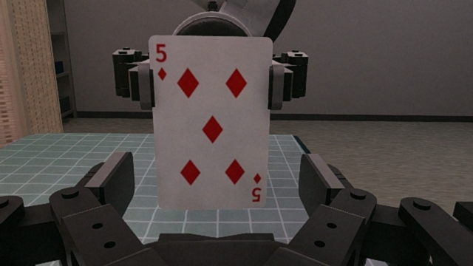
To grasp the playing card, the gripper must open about six centimetres.
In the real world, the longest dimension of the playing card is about eight centimetres.
